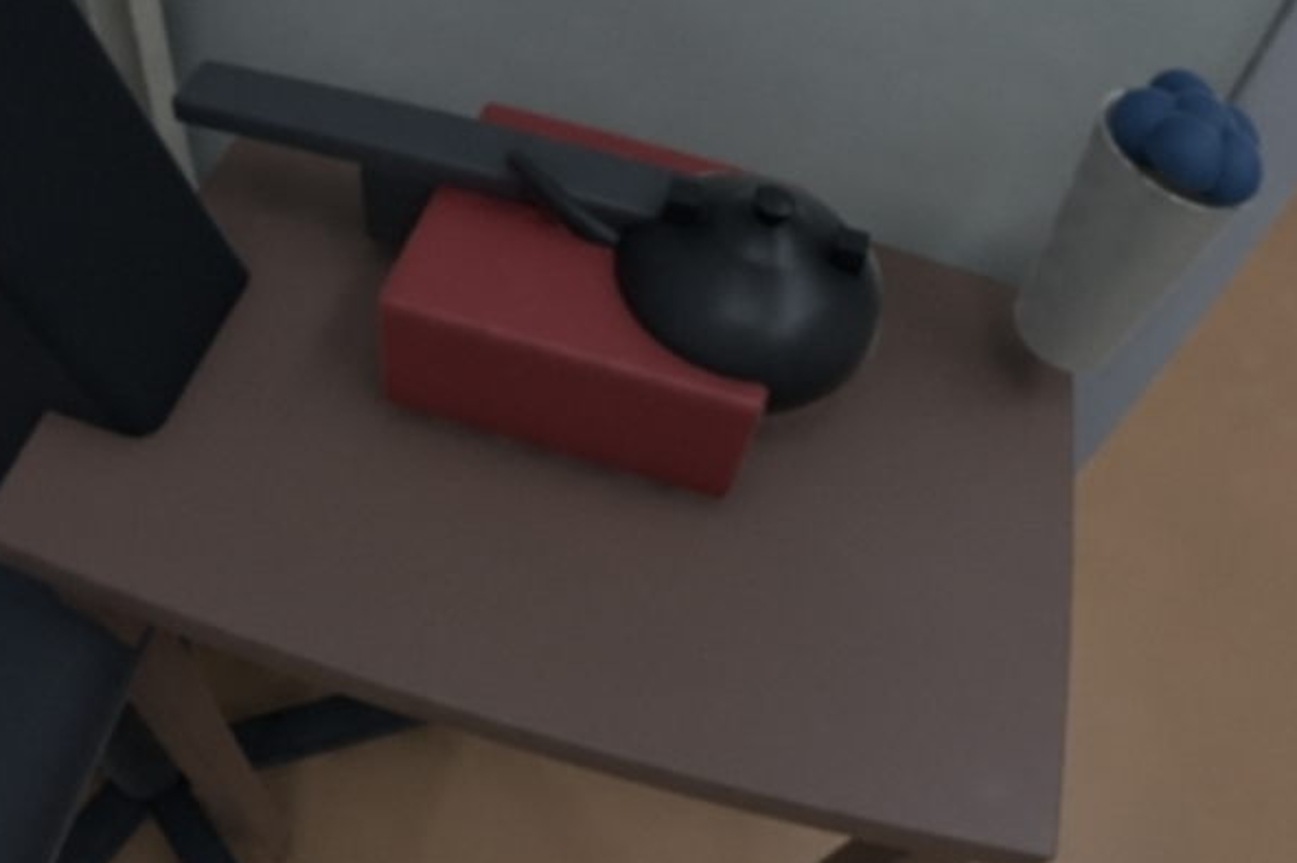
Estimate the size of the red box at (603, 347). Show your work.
Real size: about 13.8 cm
Opposite edges: (385, 283), (766, 395)
Size in the image = sqrt((766 - 385)^2 + (395 - 283)^2) = 397 px
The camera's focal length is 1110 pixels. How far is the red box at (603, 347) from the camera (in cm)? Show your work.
Distance from the camera = focal length * real size / size in the image = 1110 * 13.8 / 397 = 38.6 cm
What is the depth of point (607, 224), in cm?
40.7
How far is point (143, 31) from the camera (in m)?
0.466
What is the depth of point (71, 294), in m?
0.361
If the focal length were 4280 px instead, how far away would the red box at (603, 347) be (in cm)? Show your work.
Distance from the camera = focal length * real size / size in the image = 4280 * 13.8 / 397 = 148.8 cm
